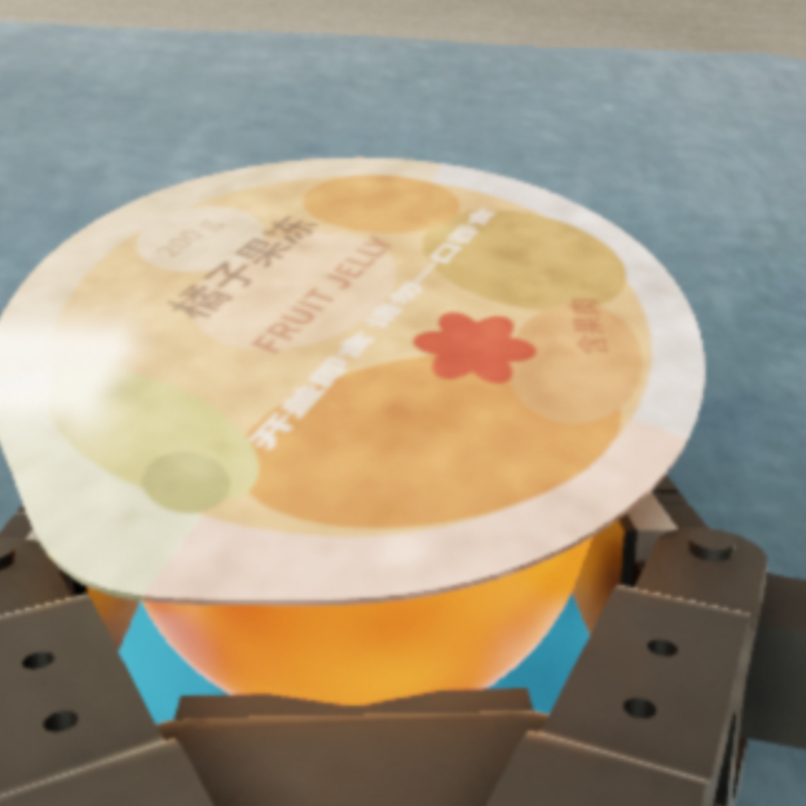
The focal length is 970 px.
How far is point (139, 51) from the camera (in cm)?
56.1
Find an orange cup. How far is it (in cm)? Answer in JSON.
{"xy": [249, 483], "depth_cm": 10.2}
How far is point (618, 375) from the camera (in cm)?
11.7
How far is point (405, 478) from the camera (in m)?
0.103
